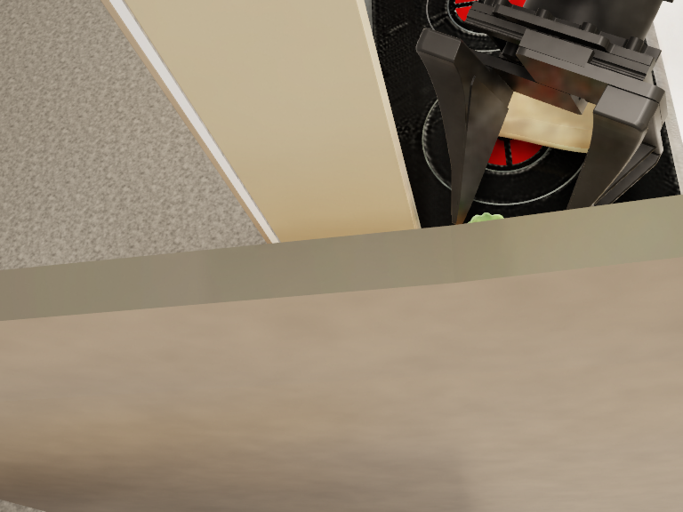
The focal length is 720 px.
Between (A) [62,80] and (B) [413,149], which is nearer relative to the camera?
(B) [413,149]

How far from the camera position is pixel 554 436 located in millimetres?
535

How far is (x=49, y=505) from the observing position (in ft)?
2.764

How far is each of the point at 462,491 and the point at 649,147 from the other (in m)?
0.492

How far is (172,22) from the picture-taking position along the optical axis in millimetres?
246

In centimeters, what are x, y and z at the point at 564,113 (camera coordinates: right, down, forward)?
(13.4, -8.6, 43.4)

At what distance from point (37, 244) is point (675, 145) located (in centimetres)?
122.8

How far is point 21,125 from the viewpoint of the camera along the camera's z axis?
1.527 meters

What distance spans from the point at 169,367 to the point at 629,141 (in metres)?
0.261

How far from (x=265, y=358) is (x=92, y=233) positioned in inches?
42.34

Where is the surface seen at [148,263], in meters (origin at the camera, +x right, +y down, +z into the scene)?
(-0.088, 0.003, 0.330)

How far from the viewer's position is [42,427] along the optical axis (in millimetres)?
523

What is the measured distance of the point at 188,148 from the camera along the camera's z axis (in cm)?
140.5

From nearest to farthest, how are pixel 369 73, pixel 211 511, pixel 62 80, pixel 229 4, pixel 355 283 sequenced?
pixel 229 4 < pixel 369 73 < pixel 355 283 < pixel 211 511 < pixel 62 80

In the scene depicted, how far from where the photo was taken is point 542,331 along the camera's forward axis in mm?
346

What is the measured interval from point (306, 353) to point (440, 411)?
142 mm

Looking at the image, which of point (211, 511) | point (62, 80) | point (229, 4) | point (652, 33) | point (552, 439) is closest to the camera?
point (229, 4)

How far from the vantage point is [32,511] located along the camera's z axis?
115.3cm

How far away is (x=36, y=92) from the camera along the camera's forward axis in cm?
156.0

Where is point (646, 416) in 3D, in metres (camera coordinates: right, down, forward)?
(0.206, 0.108, 0.486)

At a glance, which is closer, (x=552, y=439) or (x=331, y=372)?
(x=331, y=372)

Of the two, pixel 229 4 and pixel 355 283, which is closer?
pixel 229 4

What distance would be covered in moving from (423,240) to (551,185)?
172mm
